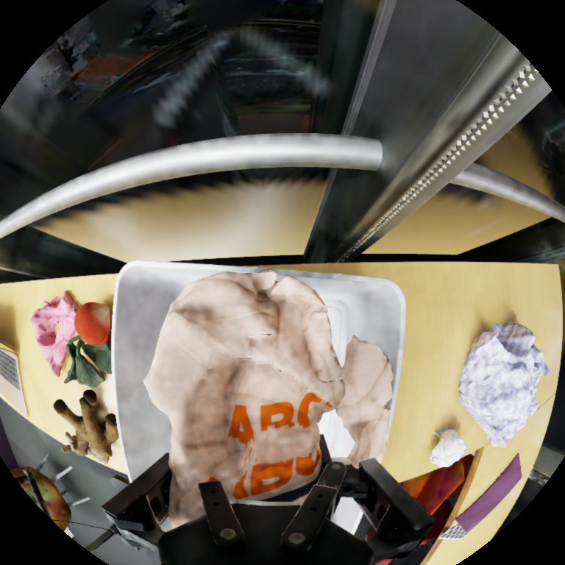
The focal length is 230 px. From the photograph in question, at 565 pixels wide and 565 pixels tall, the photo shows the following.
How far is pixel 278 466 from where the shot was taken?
88 mm

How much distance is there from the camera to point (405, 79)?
0.11 m

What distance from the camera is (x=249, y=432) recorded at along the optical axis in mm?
114

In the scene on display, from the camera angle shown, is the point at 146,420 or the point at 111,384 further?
the point at 111,384

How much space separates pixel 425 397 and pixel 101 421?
2.174 feet

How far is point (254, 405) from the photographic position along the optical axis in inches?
4.70

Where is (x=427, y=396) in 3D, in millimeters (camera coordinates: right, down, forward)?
(270, 213, 328)

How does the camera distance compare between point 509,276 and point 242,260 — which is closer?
point 509,276

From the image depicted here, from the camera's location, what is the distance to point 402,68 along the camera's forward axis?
0.359 ft

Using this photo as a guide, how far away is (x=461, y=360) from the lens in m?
0.34

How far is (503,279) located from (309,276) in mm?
519

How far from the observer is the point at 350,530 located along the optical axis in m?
0.16

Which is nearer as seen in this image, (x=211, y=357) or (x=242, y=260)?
(x=211, y=357)

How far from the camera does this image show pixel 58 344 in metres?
0.31

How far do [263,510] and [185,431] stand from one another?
0.176 feet

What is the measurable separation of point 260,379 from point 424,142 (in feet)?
0.65

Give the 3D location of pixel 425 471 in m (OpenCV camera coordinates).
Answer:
(0.310, 0.410, 0.303)
